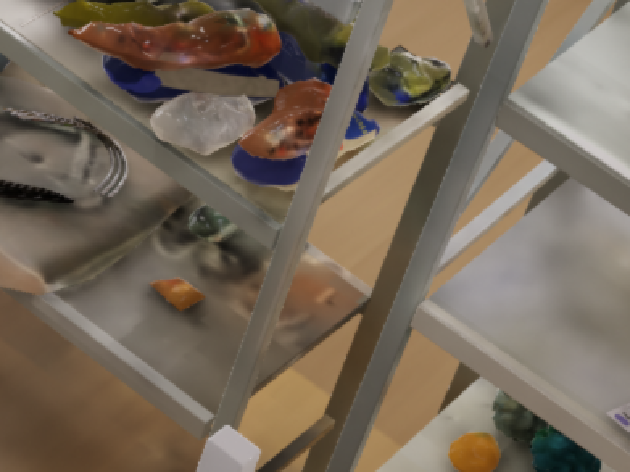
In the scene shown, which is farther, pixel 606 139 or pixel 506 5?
pixel 506 5

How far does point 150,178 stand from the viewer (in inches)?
194.23

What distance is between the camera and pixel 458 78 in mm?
4554

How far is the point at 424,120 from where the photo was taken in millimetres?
4446

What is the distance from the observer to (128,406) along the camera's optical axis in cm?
523.2

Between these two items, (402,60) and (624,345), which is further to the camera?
(402,60)

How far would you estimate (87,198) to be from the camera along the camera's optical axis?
15.914 feet

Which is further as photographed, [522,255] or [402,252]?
[402,252]

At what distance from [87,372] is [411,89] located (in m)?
1.08

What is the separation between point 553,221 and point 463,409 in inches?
18.60

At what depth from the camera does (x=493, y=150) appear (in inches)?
161.93

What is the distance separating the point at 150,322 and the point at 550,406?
0.87 meters

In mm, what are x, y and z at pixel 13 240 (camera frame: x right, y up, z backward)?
(-516, -8, -4728)

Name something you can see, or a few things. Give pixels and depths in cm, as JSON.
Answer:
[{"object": "small orange packet", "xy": [171, 289], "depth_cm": 474.7}]

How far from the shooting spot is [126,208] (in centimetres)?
486.0

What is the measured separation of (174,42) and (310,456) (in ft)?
3.77

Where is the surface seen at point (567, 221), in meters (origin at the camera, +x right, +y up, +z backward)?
(0.406, 0.023, -4.412)

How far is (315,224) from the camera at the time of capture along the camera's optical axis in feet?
18.87
